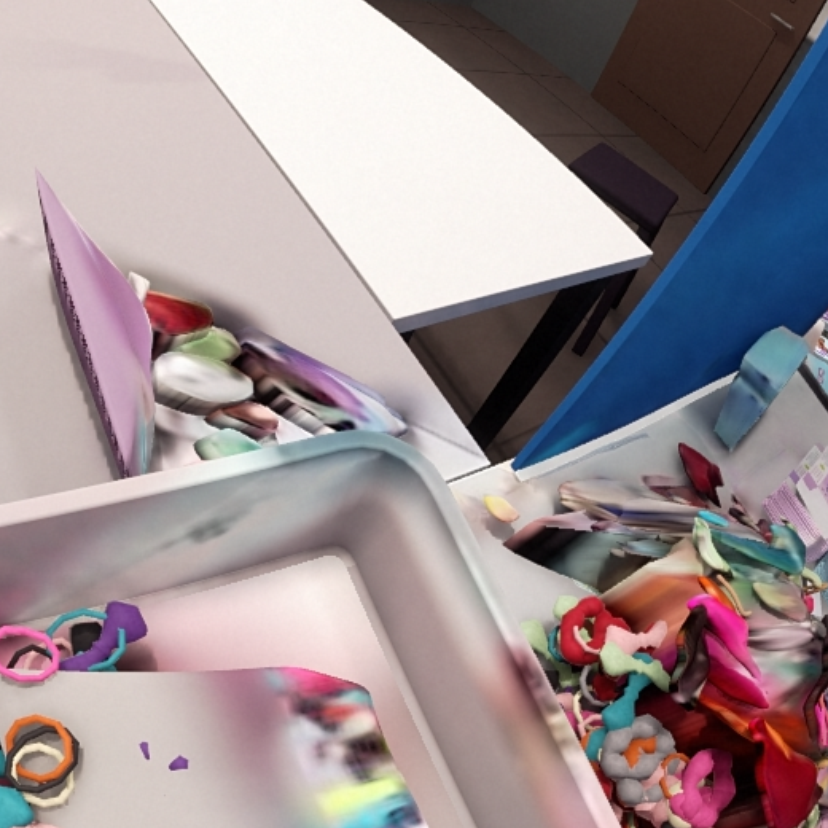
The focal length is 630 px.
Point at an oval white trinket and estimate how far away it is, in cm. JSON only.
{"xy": [188, 386], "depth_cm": 43.6}
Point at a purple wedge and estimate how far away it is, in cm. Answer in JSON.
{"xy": [112, 335], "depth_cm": 35.5}
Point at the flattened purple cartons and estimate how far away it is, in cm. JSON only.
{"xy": [827, 476], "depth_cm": 50.2}
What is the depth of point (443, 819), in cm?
29.8
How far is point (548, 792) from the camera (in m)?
0.257
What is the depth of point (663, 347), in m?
0.407
